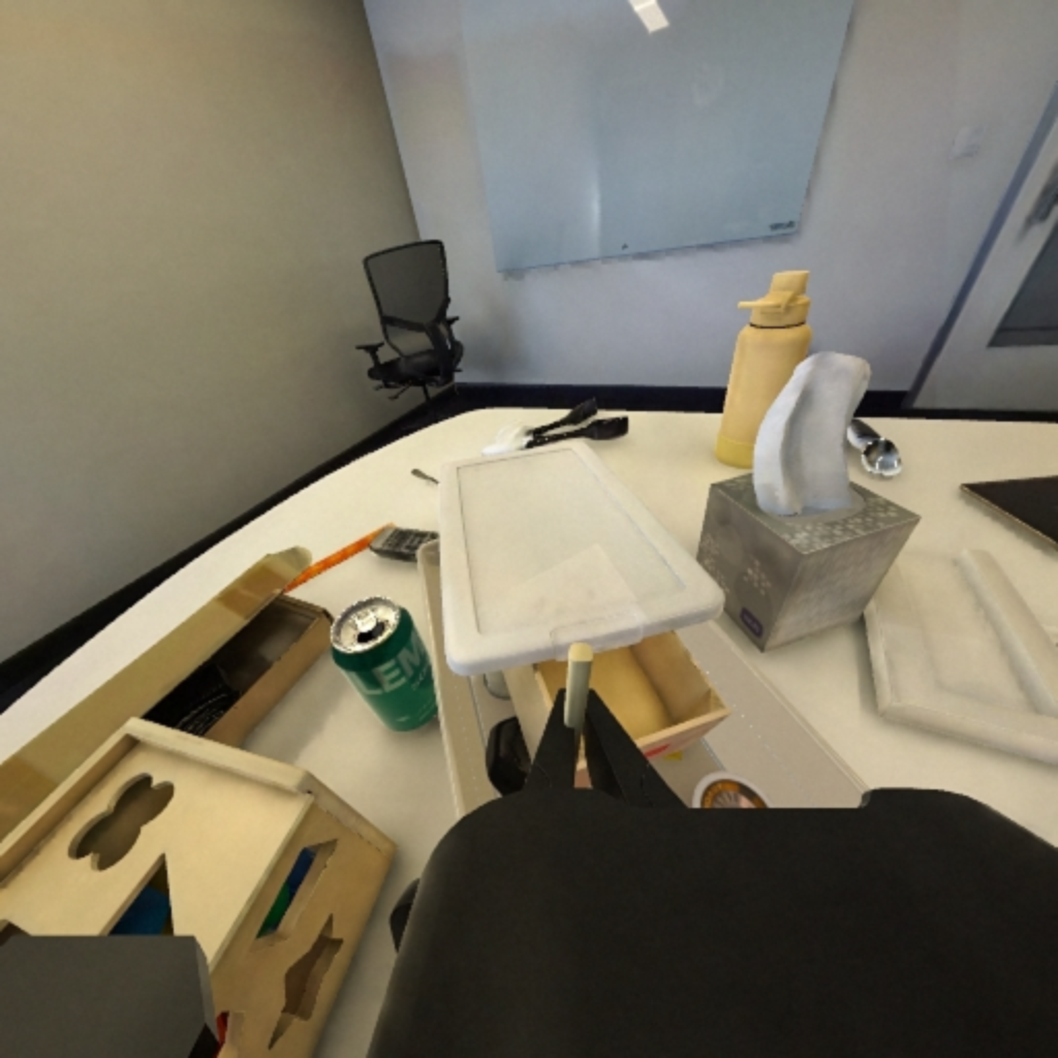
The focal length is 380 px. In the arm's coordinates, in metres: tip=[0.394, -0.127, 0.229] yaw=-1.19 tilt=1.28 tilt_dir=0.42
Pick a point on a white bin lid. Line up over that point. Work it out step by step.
White bin lid: at (550, 552)
Where the gripper would land: (589, 855)
Gap right in the image ≈ -0.008 m
Gap up in the image ≈ 0.181 m
Image right, in the arm's axes = (cos(yaw), sin(yaw)) = (cos(-1.19), sin(-1.19)) = (0.372, -0.928)
Image up, in the arm's axes = (-sin(yaw), cos(yaw)) = (0.928, 0.372)
Move = gap right * image right + gap up * image up = -0.008 * (0.372, -0.928) + 0.181 * (0.928, 0.372) = (0.165, 0.075) m
Target = tip + move = (0.394, -0.127) + (0.165, 0.075) = (0.559, -0.052) m
Distance to move = sqrt(0.165^2 + 0.075^2) = 0.181 m
Lined up before moving (within 0.02 m)? 0.181 >= 0.02, so no
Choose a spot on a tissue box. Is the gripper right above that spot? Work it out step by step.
Tissue box: at (788, 571)
Where the gripper would land: (589, 855)
Gap right in the image ≈ 0.180 m
Gap up in the image ≈ 0.152 m
Image right, in the arm's axes = (cos(yaw), sin(yaw)) = (cos(-1.19), sin(-1.19)) = (0.372, -0.928)
Image up, in the arm's axes = (-sin(yaw), cos(yaw)) = (0.928, 0.372)
Move = gap right * image right + gap up * image up = 0.180 * (0.372, -0.928) + 0.152 * (0.928, 0.372) = (0.208, -0.110) m
Target = tip + move = (0.394, -0.127) + (0.208, -0.110) = (0.602, -0.237) m
Distance to move = sqrt(0.208^2 + (-0.110)^2) = 0.235 m
Lined up (within 0.02 m)? 0.235 >= 0.02, so no
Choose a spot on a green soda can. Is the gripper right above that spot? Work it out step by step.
Green soda can: at (364, 656)
Where the gripper would land: (589, 855)
Gap right in the image ≈ -0.151 m
Gap up in the image ≈ 0.095 m
Image right, in the arm's axes = (cos(yaw), sin(yaw)) = (cos(-1.19), sin(-1.19)) = (0.372, -0.928)
Image up, in the arm's axes = (-sin(yaw), cos(yaw)) = (0.928, 0.372)
Move = gap right * image right + gap up * image up = -0.151 * (0.372, -0.928) + 0.095 * (0.928, 0.372) = (0.032, 0.175) m
Target = tip + move = (0.394, -0.127) + (0.032, 0.175) = (0.426, 0.048) m
Distance to move = sqrt(0.032^2 + 0.175^2) = 0.178 m
Lined up (within 0.02 m)? 0.178 >= 0.02, so no
